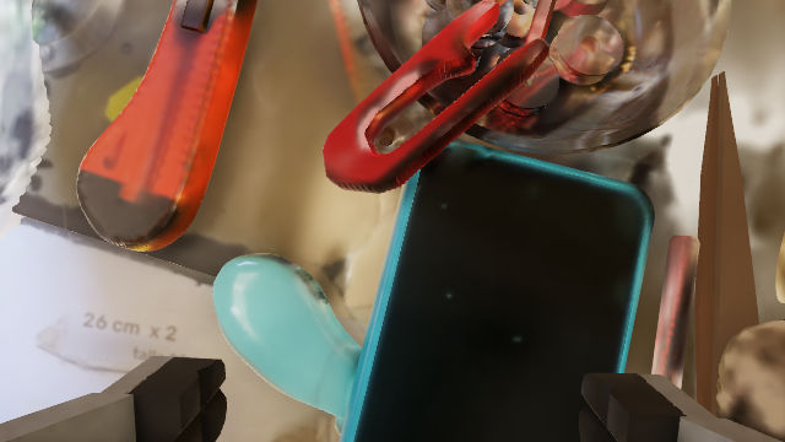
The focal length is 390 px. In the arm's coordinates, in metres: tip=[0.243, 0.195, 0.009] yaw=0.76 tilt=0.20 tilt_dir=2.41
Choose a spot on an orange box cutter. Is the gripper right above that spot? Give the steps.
Orange box cutter: pixel (176, 112)
Going straight down, the gripper lands at: (403, 358)
Offset right in the picture ≈ -0.080 m
Offset up in the picture ≈ 0.076 m
Picture right, in the arm's axes = (cos(yaw), sin(yaw)) = (cos(0.76), sin(0.76)) = (0.725, 0.689)
Picture up, in the arm's axes = (-sin(yaw), cos(yaw)) = (-0.689, 0.725)
Move = offset right × picture right + offset up × picture up = -0.080 × (0.725, 0.689) + 0.076 × (-0.689, 0.725) = (-0.110, 0.000) m
Target = tip + move = (0.243, 0.195) + (-0.110, 0.000) = (0.133, 0.195) m
Length of the move = √((-0.110)² + 0.000²) = 0.110 m
Lined up (within 0.02 m)? 0.110 ≥ 0.02, so no
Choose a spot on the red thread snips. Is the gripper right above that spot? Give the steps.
Red thread snips: pixel (357, 166)
Going straight down, the gripper lands at: (403, 358)
Offset right in the picture ≈ -0.012 m
Offset up in the picture ≈ 0.053 m
Picture right, in the arm's axes = (cos(yaw), sin(yaw)) = (cos(0.76), sin(0.76)) = (0.725, 0.689)
Picture up, in the arm's axes = (-sin(yaw), cos(yaw)) = (-0.689, 0.725)
Move = offset right × picture right + offset up × picture up = -0.012 × (0.725, 0.689) + 0.053 × (-0.689, 0.725) = (-0.045, 0.030) m
Target = tip + move = (0.243, 0.195) + (-0.045, 0.030) = (0.198, 0.225) m
Length of the move = √((-0.045)² + 0.030²) = 0.054 m
Lined up (within 0.02 m)? 0.054 ≥ 0.02, so no
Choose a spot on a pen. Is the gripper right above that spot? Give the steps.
Pen: pixel (683, 278)
Going straight down, the gripper lands at: (403, 358)
Offset right in the picture ≈ 0.091 m
Offset up in the picture ≈ 0.025 m
Picture right, in the arm's axes = (cos(yaw), sin(yaw)) = (cos(0.76), sin(0.76)) = (0.725, 0.689)
Picture up, in the arm's axes = (-sin(yaw), cos(yaw)) = (-0.689, 0.725)
Move = offset right × picture right + offset up × picture up = 0.091 × (0.725, 0.689) + 0.025 × (-0.689, 0.725) = (0.049, 0.081) m
Target = tip + move = (0.243, 0.195) + (0.049, 0.081) = (0.292, 0.276) m
Length of the move = √(0.049² + 0.081²) = 0.095 m
Lined up (within 0.02 m)? 0.095 ≥ 0.02, so no
